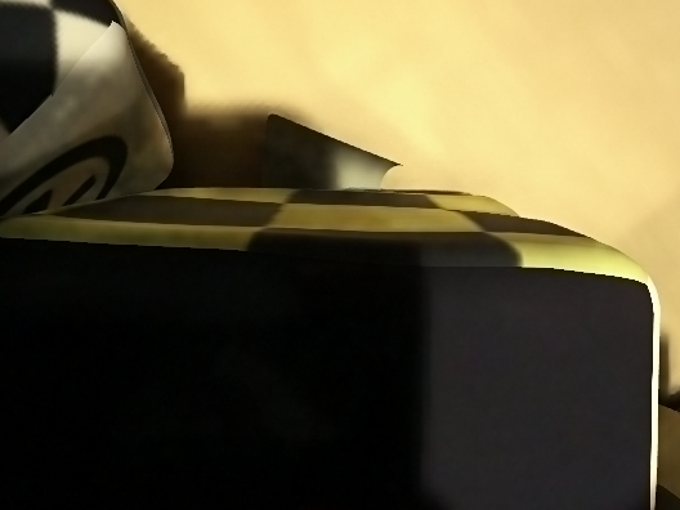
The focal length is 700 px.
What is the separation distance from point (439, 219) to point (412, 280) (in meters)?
0.026

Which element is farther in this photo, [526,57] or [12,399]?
[526,57]

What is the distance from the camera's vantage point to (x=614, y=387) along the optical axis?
0.223 ft

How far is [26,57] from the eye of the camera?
75 mm

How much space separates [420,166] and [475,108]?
1.9 centimetres

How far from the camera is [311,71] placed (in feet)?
0.510

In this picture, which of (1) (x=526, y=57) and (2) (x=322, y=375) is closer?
(2) (x=322, y=375)

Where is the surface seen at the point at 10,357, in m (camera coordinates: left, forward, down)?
(0.032, 0.068, 0.010)

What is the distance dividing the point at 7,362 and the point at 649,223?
0.142 meters

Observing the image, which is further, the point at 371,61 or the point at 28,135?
the point at 371,61

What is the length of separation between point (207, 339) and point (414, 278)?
0.067 feet

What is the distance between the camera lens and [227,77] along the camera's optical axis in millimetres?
154

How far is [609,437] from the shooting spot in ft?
0.226

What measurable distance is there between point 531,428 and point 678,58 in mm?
130

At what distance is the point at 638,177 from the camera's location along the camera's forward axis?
0.162 meters

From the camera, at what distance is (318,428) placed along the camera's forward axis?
6.7 cm

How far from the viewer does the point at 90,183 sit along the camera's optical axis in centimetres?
10.2

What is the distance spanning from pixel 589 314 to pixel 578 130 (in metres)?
0.105

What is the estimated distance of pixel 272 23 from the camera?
0.155 meters

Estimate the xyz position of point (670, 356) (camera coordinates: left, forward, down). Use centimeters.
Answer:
(-7.8, 16.3, 2.4)

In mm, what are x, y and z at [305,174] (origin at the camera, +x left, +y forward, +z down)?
(7, 152, -18)
